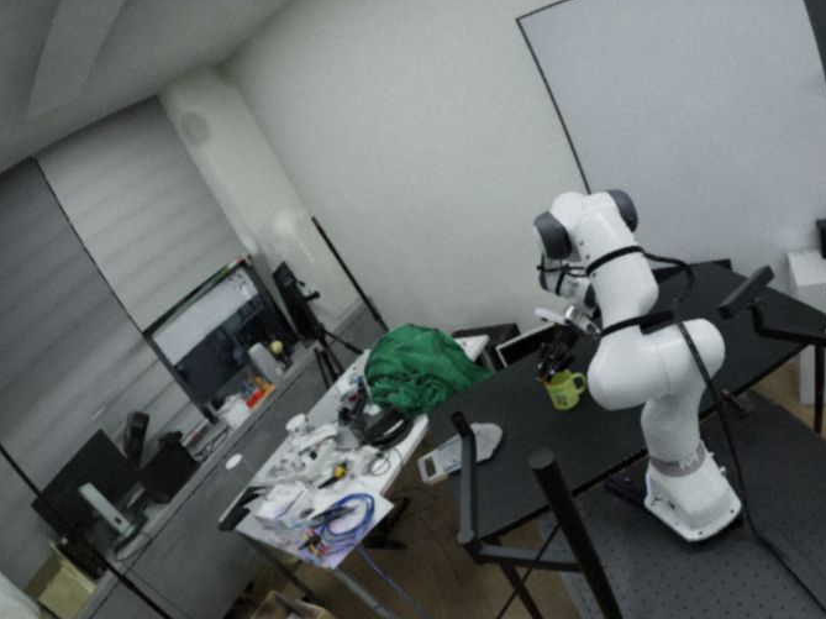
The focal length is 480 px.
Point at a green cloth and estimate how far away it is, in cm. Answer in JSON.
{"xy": [430, 378], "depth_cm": 182.2}
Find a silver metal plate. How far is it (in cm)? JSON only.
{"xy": [447, 458], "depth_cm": 146.9}
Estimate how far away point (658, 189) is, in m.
1.883
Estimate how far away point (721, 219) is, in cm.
182.1
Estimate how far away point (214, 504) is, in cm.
224.2
